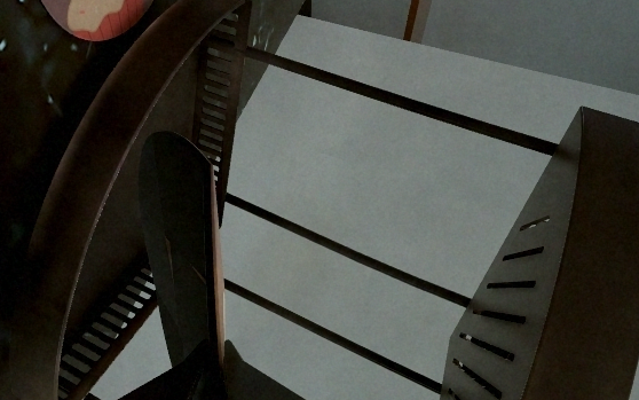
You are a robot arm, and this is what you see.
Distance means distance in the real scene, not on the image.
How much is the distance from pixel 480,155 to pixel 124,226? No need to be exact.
Roughly 115 cm.
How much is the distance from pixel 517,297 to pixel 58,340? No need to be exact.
Roughly 29 cm.
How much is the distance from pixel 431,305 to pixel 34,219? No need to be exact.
Roughly 102 cm.
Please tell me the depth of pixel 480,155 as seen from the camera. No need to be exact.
Roughly 143 cm.
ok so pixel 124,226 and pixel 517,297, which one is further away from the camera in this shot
Pixel 124,226.
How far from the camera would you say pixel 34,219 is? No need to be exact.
Roughly 35 cm.
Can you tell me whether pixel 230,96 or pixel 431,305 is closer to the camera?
Pixel 230,96.
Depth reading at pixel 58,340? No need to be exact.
Roughly 32 cm.
